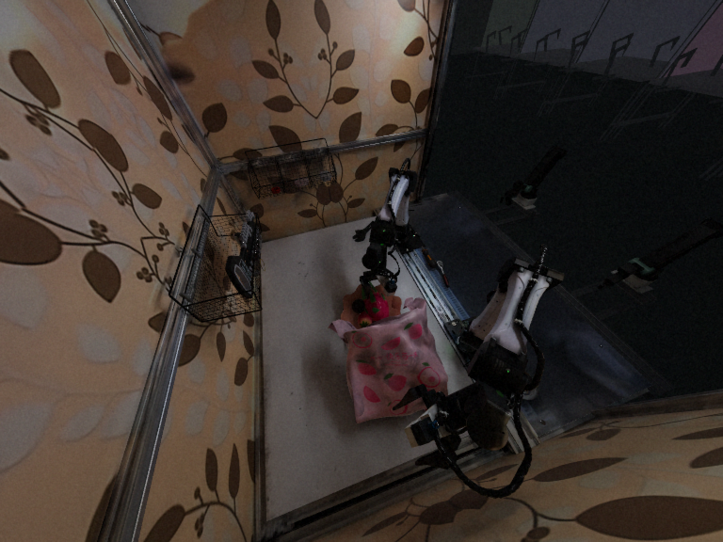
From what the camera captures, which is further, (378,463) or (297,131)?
(297,131)

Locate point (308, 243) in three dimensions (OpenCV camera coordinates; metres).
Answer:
(-0.295, -0.154, 1.192)

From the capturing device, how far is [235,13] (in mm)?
657

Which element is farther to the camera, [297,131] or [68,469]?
[297,131]

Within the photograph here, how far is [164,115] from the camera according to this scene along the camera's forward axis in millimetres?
680

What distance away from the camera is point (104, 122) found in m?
0.452

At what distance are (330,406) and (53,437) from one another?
576mm

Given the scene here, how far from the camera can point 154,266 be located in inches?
18.69

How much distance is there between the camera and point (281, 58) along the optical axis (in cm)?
75.5

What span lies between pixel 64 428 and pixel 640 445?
2.926ft

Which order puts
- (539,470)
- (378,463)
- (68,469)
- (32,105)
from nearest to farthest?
1. (68,469)
2. (32,105)
3. (539,470)
4. (378,463)

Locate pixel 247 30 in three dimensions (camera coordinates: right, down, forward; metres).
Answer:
(-0.366, -0.770, 0.687)

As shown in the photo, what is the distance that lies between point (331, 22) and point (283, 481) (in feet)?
4.722

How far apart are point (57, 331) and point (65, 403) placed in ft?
0.304

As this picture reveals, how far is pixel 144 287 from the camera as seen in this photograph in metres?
0.434

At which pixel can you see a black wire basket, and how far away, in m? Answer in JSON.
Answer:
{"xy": [196, 253], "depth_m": 0.583}

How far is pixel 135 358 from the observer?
0.377 metres

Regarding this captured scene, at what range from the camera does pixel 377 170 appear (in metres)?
1.173
